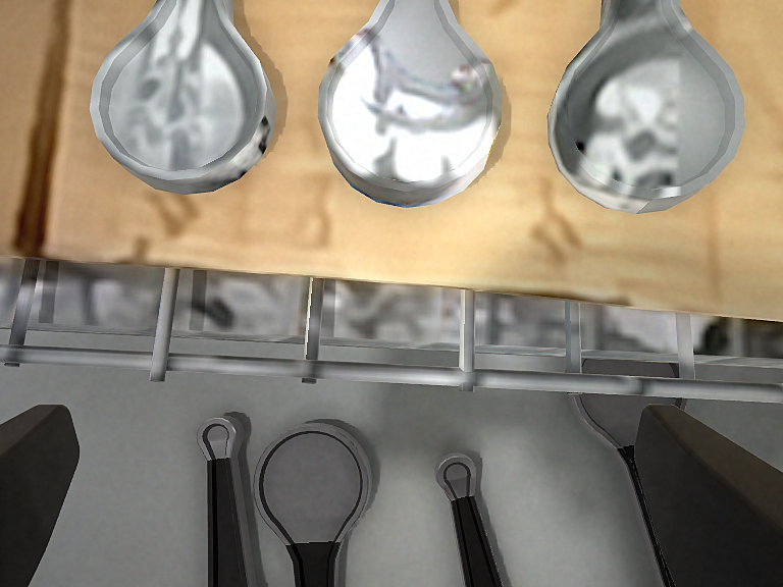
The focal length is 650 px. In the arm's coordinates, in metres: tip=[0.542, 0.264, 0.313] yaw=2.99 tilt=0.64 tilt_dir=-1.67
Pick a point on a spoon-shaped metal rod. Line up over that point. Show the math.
Spoon-shaped metal rod: at (306, 477)
Going straight down, the gripper lands at: (396, 415)
Error right in the image ≈ -0.042 m
Error up in the image ≈ -0.029 m
Image right, in the arm's axes = (cos(yaw), sin(yaw)) = (cos(2.99), sin(2.99)) = (-0.989, 0.151)
Image up, in the arm's axes = (-sin(yaw), cos(yaw)) = (-0.151, -0.989)
Move = error right × image right + error up × image up = -0.042 × (-0.989, 0.151) + (-0.029) × (-0.151, -0.989) = (0.046, 0.022) m
Target = tip + move = (0.542, 0.264) + (0.046, 0.022) = (0.588, 0.286) m
Distance to move = √(0.046² + 0.022²) = 0.051 m
Lined up to begin with (within 0.02 m)? 0.051 ≥ 0.02, so no
